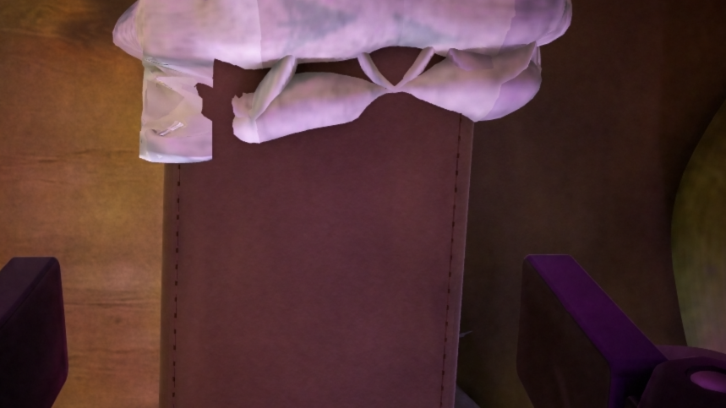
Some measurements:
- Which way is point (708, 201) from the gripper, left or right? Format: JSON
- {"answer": "right"}
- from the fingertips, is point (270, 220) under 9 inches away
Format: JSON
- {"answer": true}
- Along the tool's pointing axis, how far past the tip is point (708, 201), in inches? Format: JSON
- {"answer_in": 11.0}
